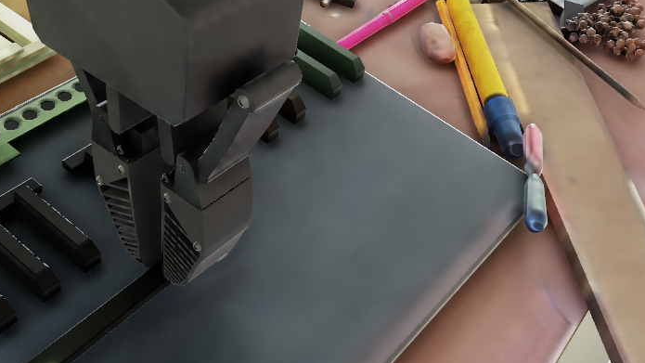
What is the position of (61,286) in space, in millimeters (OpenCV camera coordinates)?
(-117, 47, 358)

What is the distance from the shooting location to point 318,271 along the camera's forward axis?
1.277 feet

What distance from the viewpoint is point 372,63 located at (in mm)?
552

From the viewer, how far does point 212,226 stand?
298 mm

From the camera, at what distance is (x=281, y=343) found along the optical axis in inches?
14.09

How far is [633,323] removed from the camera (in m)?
0.420

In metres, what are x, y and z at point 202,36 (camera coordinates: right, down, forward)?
(-0.034, -0.041, 0.226)

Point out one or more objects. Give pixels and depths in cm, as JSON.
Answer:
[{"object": "yellow marker", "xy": [483, 58], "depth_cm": 54.7}]

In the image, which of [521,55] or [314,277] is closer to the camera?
[314,277]

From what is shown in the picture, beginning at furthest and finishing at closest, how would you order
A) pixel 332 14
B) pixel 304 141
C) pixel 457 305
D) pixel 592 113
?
pixel 332 14 > pixel 592 113 > pixel 304 141 > pixel 457 305

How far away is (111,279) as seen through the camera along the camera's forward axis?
1.197 feet

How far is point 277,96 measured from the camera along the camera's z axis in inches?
9.87

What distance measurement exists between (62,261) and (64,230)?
0.016 meters

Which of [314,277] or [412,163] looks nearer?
[314,277]

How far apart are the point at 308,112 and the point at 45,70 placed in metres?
0.166

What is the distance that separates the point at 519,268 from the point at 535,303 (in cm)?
2.3

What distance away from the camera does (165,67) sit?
234mm

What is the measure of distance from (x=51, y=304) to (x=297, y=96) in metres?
0.181
